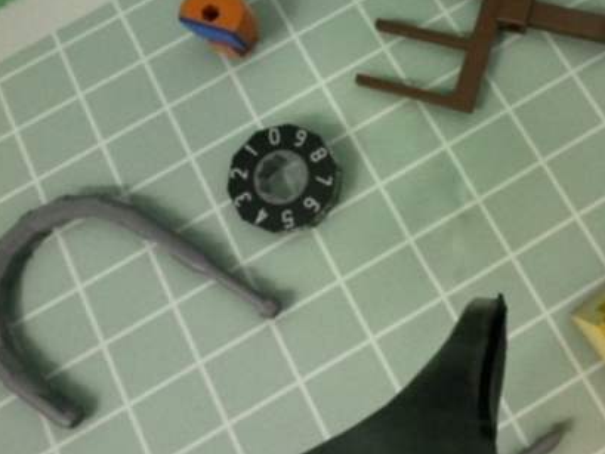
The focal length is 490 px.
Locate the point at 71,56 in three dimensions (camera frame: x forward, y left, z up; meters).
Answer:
(0.396, 0.141, 0.119)

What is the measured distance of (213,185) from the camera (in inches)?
13.65

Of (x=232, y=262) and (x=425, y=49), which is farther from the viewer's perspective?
(x=232, y=262)

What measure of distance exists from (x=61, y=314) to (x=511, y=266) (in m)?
0.277

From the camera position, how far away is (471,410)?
0.218ft

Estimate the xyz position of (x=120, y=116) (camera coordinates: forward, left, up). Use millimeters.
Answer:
(377, 106, 76)

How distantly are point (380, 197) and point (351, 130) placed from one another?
0.048m

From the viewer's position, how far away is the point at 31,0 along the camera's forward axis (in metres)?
0.415

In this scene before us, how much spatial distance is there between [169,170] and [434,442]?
32.0 cm

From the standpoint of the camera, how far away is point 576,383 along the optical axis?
251 mm

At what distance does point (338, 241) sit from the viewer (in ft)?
1.024

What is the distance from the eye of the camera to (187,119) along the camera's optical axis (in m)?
0.359

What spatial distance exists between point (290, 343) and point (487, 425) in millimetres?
259

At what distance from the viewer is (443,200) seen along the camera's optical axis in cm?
29.0

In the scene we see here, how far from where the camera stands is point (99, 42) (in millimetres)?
390

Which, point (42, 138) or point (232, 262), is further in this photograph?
point (42, 138)
